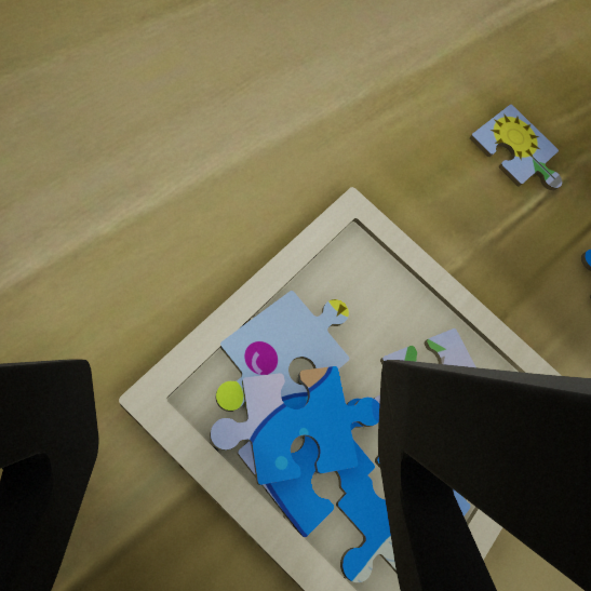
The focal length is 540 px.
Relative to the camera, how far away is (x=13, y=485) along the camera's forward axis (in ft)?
0.201

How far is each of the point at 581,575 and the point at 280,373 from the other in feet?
0.457

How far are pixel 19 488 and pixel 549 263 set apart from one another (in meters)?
0.205

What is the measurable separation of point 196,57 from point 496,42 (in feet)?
0.474

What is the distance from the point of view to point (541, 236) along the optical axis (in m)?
0.218

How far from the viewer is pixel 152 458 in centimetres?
15.2

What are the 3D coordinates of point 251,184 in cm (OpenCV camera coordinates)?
(-1.6, -4.0, 19.3)

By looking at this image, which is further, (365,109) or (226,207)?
(365,109)

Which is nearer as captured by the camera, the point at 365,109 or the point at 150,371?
the point at 150,371

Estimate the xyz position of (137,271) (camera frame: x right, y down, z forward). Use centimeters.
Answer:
(-5.0, -0.8, 17.1)

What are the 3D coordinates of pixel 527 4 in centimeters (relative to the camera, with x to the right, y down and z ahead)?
(11.7, -14.7, 27.2)

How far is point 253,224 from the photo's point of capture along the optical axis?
7.38 inches

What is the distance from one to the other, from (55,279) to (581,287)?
0.193m

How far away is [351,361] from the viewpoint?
174mm

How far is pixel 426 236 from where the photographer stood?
0.668ft

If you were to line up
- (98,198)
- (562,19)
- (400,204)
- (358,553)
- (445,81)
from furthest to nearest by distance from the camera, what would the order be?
(562,19) > (445,81) > (400,204) > (98,198) > (358,553)

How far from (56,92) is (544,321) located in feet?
0.641

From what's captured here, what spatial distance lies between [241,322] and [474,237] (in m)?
0.101

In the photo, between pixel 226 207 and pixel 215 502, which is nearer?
pixel 215 502

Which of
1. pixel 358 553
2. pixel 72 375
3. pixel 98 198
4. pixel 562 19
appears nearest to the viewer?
pixel 72 375

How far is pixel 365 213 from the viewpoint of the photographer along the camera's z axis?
0.636ft

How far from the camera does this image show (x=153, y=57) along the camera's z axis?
20.3 centimetres

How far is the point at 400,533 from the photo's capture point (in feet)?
0.203
